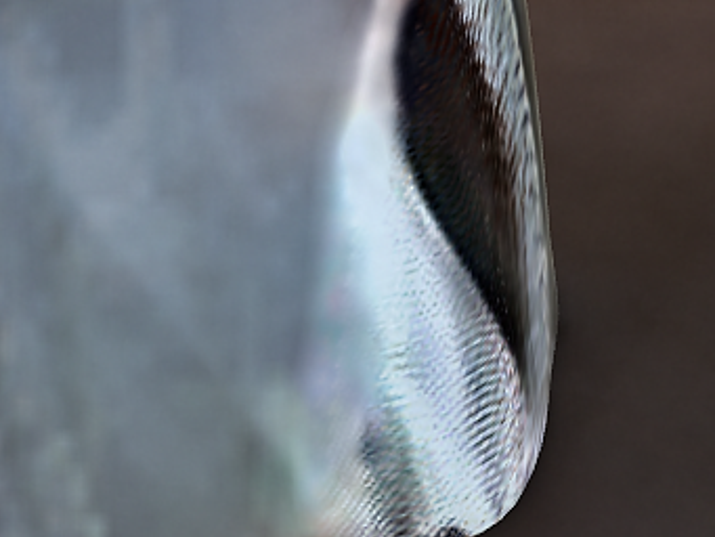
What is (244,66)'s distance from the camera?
0.58m

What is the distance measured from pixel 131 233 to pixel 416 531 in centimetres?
22.0

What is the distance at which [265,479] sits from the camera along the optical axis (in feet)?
2.09

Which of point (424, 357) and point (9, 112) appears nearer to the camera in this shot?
point (9, 112)

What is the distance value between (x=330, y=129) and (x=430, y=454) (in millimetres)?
180

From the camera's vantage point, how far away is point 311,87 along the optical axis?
22.74 inches

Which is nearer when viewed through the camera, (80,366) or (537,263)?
(80,366)

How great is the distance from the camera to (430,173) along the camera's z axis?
1.940ft

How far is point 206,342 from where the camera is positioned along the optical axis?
2.003 feet

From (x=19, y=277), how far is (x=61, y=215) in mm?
38

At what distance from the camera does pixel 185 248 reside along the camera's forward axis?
59.6cm

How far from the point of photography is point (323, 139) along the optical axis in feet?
1.92

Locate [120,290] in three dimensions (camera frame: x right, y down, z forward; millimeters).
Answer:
(-117, 11, 597)

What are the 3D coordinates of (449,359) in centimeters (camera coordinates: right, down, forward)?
(4.7, 4.6, 62.0)

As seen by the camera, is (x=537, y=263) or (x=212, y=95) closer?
(x=212, y=95)

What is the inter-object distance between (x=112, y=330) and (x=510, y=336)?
8.10 inches

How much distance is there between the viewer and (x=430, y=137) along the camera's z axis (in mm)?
588

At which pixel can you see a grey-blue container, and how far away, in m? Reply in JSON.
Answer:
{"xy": [181, 359], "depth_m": 0.611}
